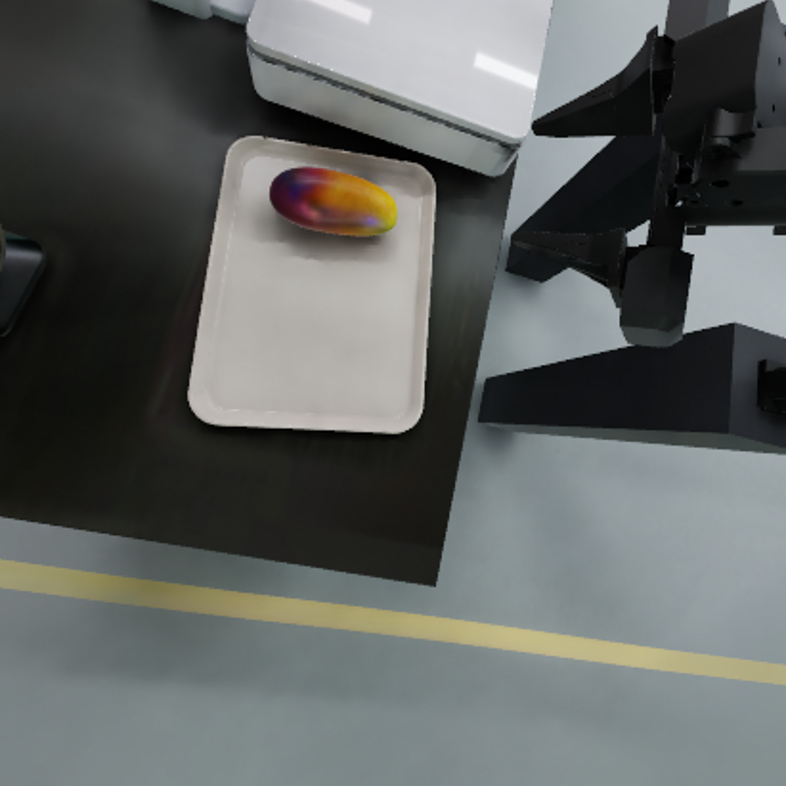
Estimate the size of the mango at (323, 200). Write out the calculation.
Real size ≈ 13.0 cm
Opposite edges: (269, 189), (397, 215)
Apparent size = √((397 - 269)² + (215 - 189)²) = 131 px
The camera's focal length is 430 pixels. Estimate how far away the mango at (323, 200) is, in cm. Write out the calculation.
Distance = focal length · real size / apparent size = 430 · 13.0 / 131 = 42.7 cm
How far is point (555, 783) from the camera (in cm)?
119.7
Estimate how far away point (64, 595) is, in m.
1.024
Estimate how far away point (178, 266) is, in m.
0.446
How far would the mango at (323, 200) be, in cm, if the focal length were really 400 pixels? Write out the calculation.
Distance = focal length · real size / apparent size = 400 · 13.0 / 131 = 39.7 cm
